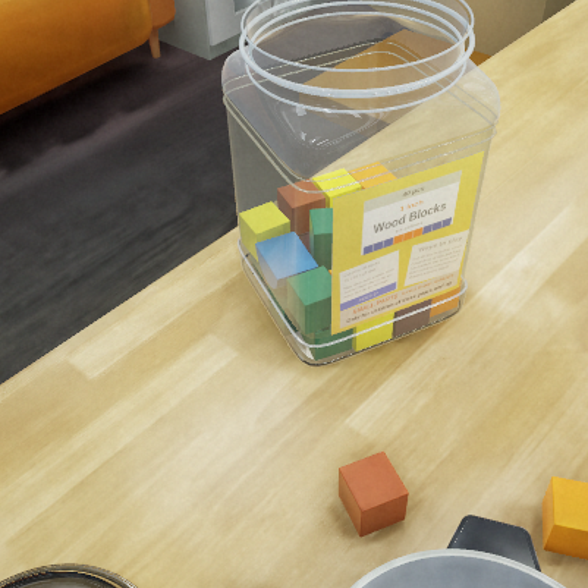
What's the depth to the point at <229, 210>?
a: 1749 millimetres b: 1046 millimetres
a
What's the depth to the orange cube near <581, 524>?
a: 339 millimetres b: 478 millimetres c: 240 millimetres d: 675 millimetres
a
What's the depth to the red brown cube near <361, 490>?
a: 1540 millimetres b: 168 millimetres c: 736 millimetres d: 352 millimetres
d
